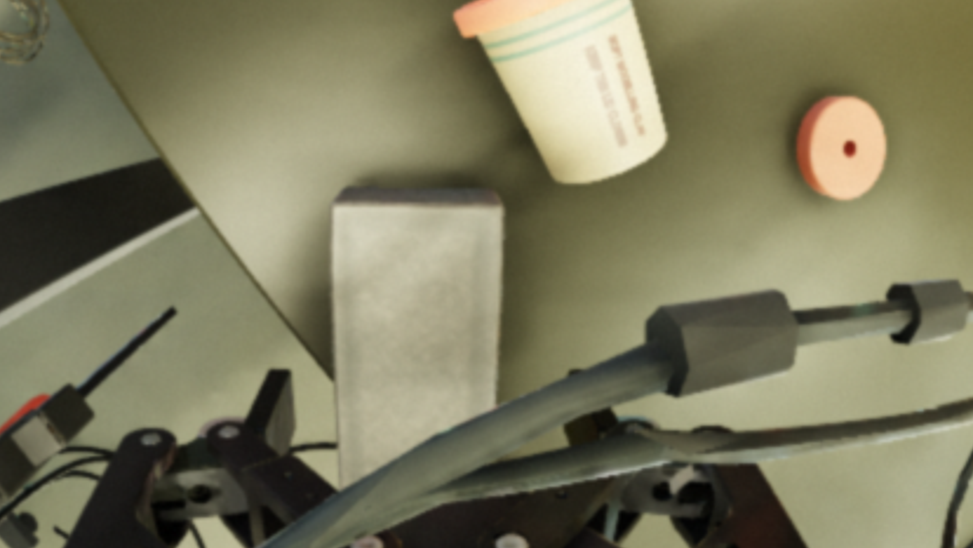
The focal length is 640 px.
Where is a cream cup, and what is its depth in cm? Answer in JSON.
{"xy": [588, 43], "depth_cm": 15.4}
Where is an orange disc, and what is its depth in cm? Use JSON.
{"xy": [847, 163], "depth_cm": 19.2}
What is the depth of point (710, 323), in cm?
6.4
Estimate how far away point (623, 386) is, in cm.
6.5
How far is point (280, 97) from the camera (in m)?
0.204
